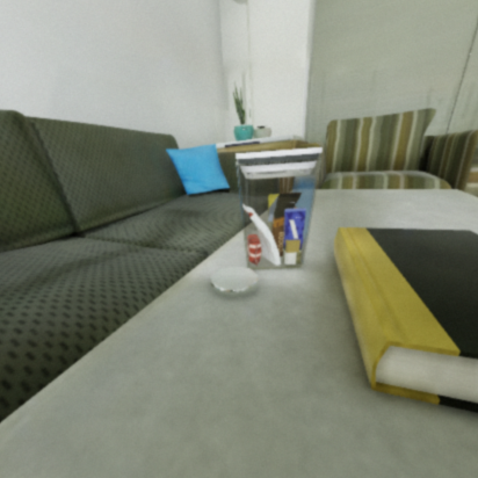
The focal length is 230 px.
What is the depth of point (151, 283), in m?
0.42
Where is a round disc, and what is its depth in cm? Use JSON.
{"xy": [229, 279], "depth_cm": 30.0}
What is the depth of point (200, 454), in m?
0.14
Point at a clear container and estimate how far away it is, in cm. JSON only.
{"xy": [287, 225], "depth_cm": 30.4}
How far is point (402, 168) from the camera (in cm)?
141.7
